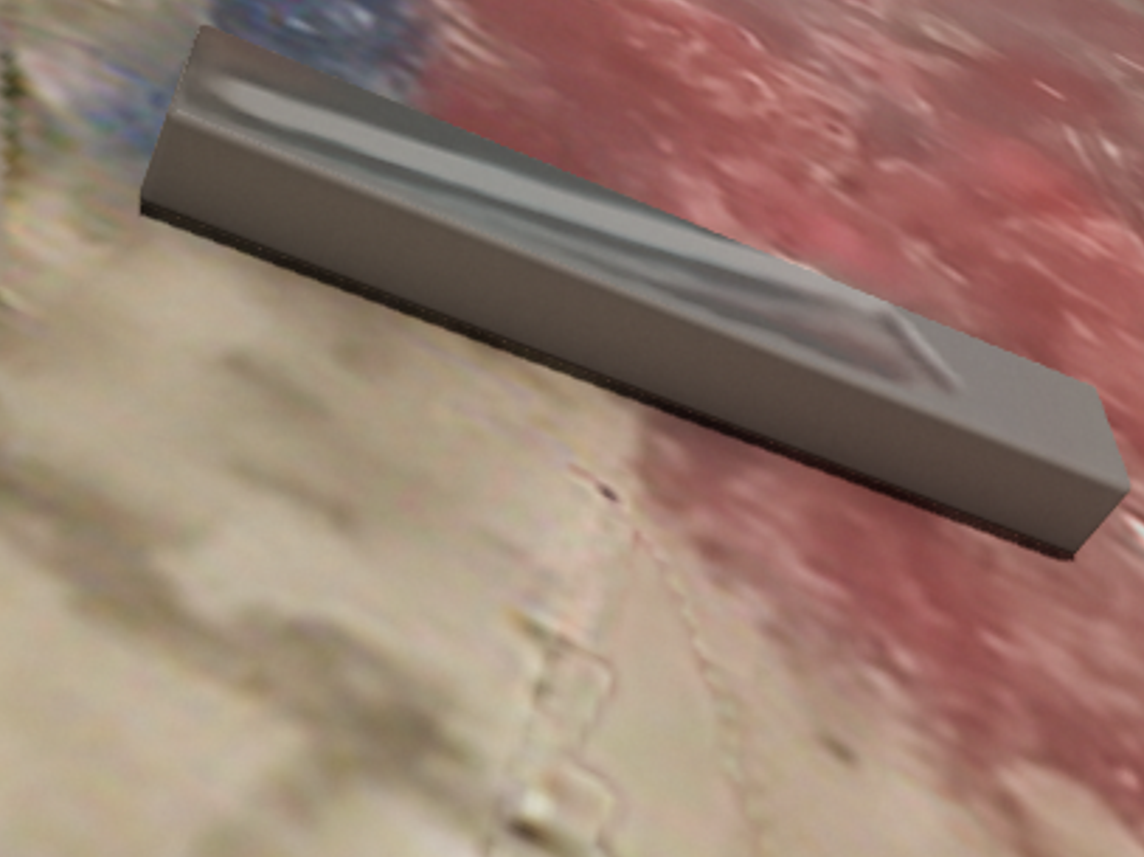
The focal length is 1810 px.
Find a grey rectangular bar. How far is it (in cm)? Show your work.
Location: (875, 358)
Edges: (168, 111), (1126, 494)
Apparent span = √((1126 − 168)² + (494 − 111)²) = 1032 px
Real span ≈ 6.1 cm
Depth = focal length × real span ÷ apparent span = 1810 × 6.1 ÷ 1032 = 10.7 cm
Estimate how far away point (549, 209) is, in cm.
10.5
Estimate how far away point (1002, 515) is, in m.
0.112
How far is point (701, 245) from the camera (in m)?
0.110
